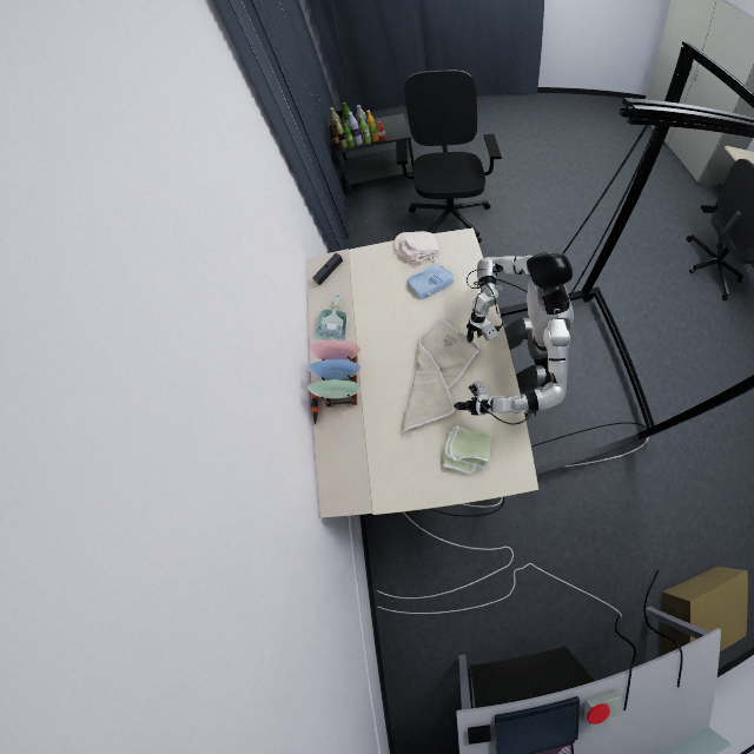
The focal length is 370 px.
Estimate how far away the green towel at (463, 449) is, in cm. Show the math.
True span: about 16.9 cm
Endpoints: (444, 445), (490, 455)
Span in the image = sqrt((490 - 444)^2 + (455 - 445)^2) = 47 px
Distance from the camera = focal length * true span / span in the image = 370 * 16.9 / 47 = 133.0 cm
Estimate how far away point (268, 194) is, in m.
1.305
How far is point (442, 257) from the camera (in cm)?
159.6
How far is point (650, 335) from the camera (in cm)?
203.6
